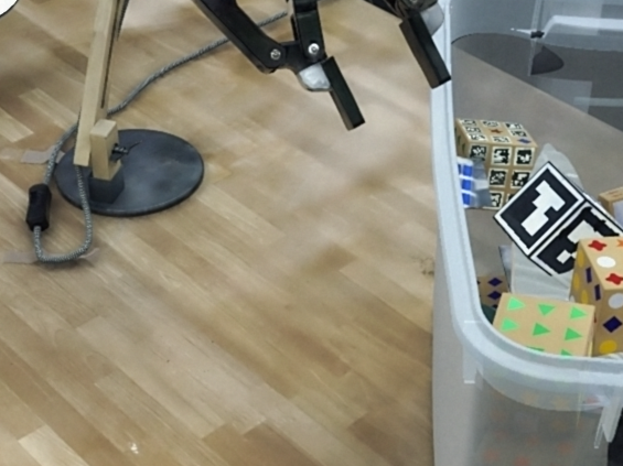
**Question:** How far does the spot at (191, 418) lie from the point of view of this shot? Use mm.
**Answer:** 1023 mm

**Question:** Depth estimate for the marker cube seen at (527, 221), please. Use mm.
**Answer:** 874 mm

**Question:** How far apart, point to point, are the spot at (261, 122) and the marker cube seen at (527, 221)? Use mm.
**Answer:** 555 mm

